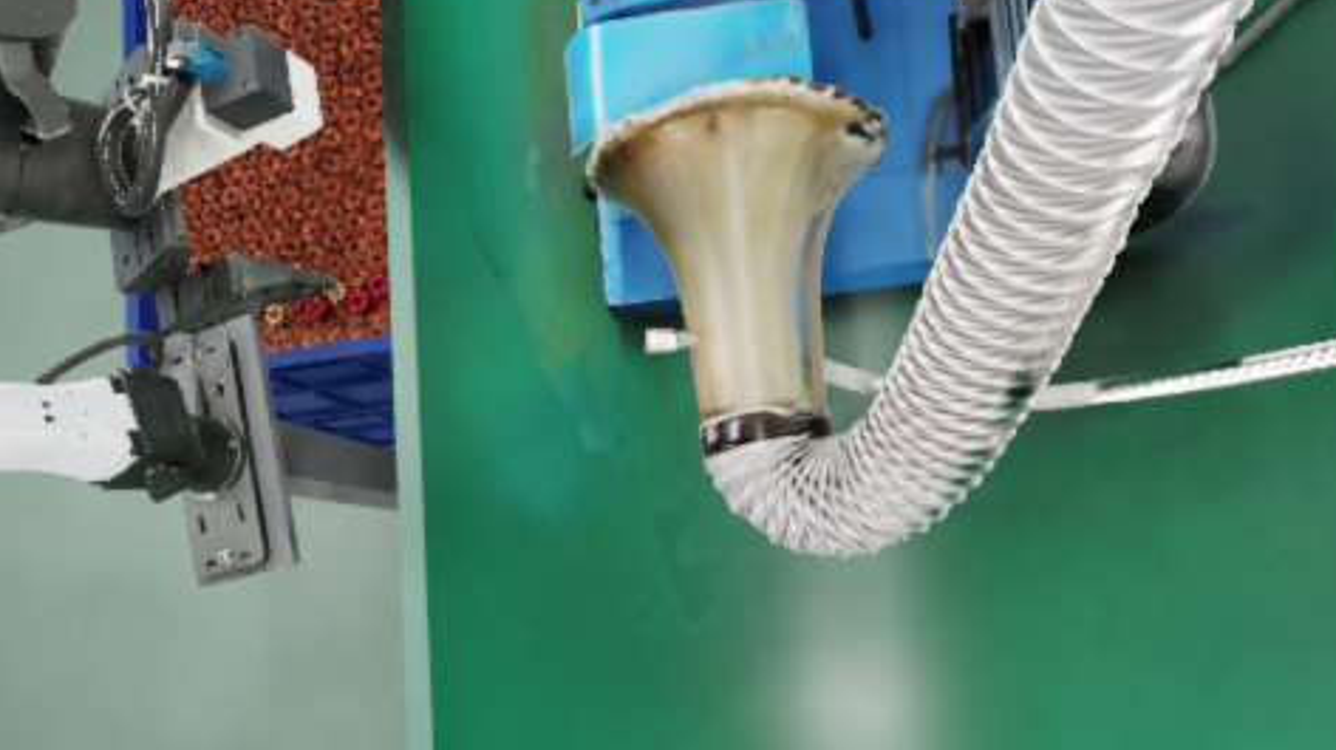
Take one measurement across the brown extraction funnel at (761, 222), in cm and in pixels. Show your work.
Real span: about 20.6 cm
Opposite edges: (713, 82), (834, 430)
Apparent span = sqrt((834 - 713)^2 + (430 - 82)^2) = 368 px
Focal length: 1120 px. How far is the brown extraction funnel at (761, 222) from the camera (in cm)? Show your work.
Distance from the camera = focal length * real span / apparent span = 1120 * 20.6 / 368 = 62.7 cm
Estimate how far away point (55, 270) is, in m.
1.991
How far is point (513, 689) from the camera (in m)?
0.867
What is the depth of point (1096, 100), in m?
0.416
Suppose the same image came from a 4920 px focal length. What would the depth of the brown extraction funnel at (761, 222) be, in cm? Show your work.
Distance from the camera = focal length * real span / apparent span = 4920 * 20.6 / 368 = 275.4 cm
